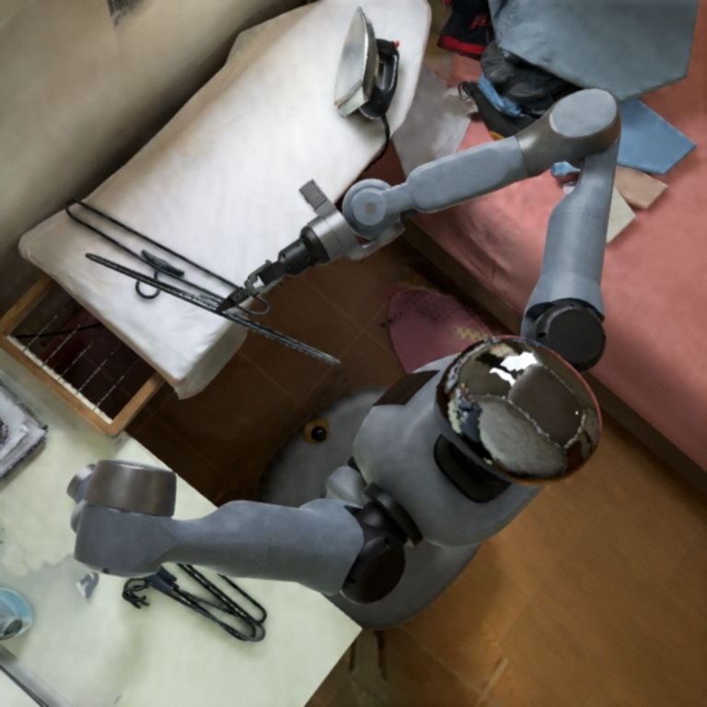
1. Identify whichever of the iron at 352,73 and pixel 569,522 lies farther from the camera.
Pixel 569,522
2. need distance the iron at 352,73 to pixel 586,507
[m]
Approx. 1.47 metres
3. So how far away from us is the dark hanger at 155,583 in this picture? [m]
Approx. 1.50 metres
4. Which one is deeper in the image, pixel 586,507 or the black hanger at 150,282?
Pixel 586,507
